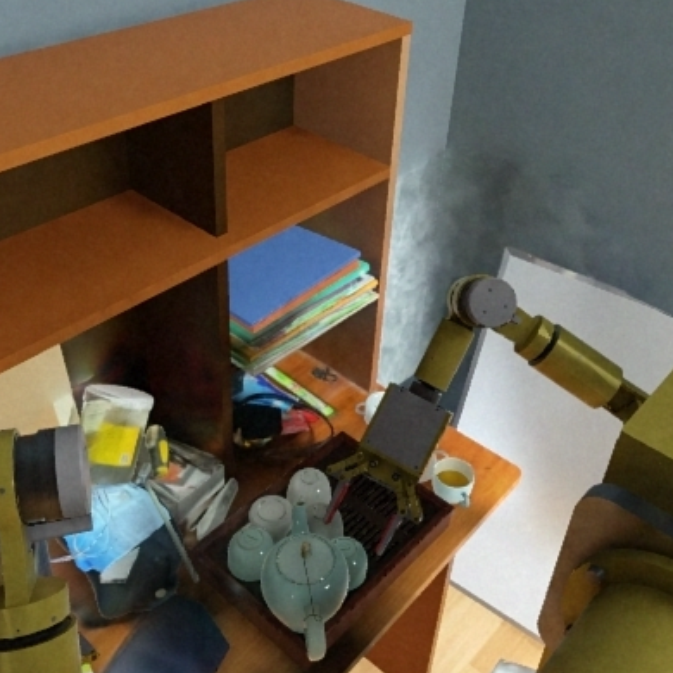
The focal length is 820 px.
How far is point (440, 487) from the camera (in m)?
1.24
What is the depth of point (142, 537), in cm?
111.7
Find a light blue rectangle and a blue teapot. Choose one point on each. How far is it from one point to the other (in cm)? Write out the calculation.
Light blue rectangle: pixel (132, 504), depth: about 114.9 cm
Blue teapot: pixel (302, 613), depth: about 96.7 cm
Difference across the image: about 26.1 cm
Depth difference = 114.9 - 96.7 = 18.2 cm
Straight-line distance = sqrt(difference across the image^2 + depth difference^2) = sqrt(26.1^2 + 18.2^2) = 31.8 cm
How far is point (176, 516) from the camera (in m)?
1.20
